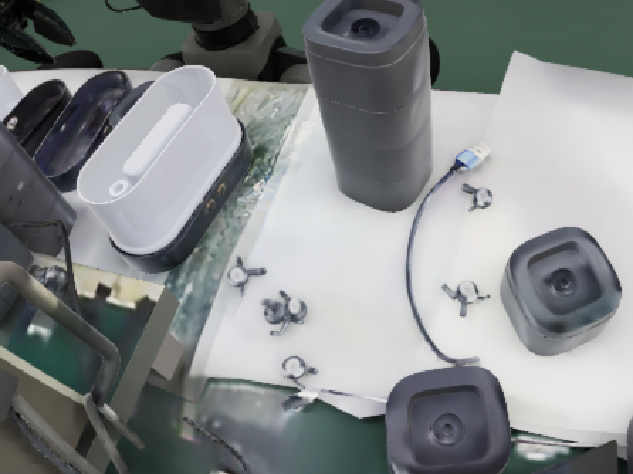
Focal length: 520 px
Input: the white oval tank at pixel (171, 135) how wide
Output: 16.3 cm
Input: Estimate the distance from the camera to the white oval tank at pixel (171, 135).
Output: 44.7 cm
